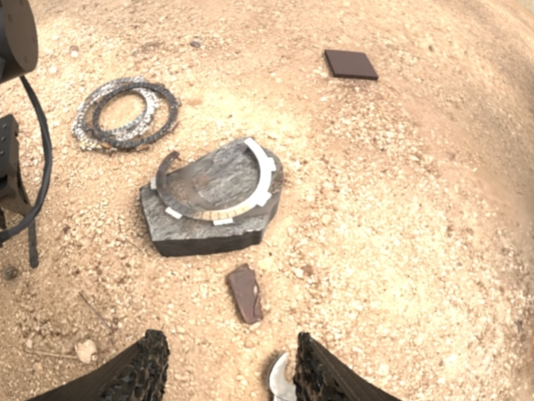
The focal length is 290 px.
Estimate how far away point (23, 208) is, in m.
0.222
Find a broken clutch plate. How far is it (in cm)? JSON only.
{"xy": [185, 211], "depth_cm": 24.9}
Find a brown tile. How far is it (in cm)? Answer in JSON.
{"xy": [337, 60], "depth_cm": 39.1}
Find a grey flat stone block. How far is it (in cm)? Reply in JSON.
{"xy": [198, 190], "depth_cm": 26.7}
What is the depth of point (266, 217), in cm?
25.0
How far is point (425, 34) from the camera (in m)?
0.480
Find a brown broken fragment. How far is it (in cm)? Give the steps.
Position in the image: (238, 282)
Edge pixels: (238, 267), (258, 322)
Size in the image = √((258 - 238)² + (322 - 267)²) = 59 px
True size ≈ 5.1 cm
Distance from the camera = focal length × true size / size in the image = 290 × 5.1 / 59 = 25.1 cm
